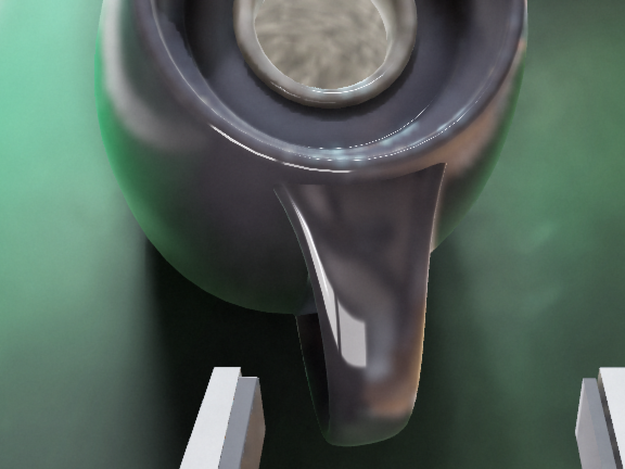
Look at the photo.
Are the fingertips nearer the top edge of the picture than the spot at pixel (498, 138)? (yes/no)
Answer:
No
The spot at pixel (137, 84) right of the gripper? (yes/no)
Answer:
No
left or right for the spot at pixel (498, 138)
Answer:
Right
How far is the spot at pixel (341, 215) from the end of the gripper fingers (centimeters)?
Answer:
5.1 cm
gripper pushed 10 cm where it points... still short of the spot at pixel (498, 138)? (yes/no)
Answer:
No
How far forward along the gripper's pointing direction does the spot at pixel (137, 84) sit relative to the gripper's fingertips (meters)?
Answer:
0.065 m
